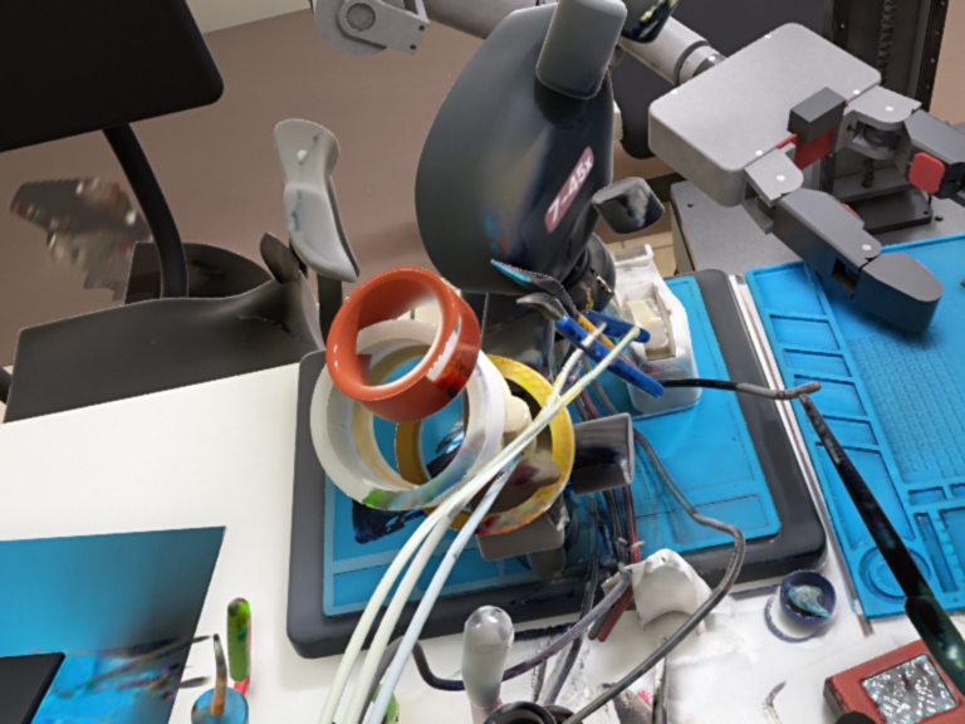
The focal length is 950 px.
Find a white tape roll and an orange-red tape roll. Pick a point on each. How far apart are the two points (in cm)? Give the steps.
White tape roll: pixel (488, 434), depth ≈ 47.0 cm
Orange-red tape roll: pixel (444, 355), depth ≈ 44.7 cm
Difference across the image ≈ 4.4 cm
Depth difference = 47.0 - 44.7 = 2.3 cm
Total distance = sqrt(difference across the image^2 + depth difference^2) = sqrt(4.4^2 + 2.3^2) = 5.0 cm
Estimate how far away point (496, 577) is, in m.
0.63
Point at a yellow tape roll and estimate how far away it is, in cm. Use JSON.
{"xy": [495, 521], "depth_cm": 52.0}
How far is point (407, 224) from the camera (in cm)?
226.0
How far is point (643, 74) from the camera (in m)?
1.57
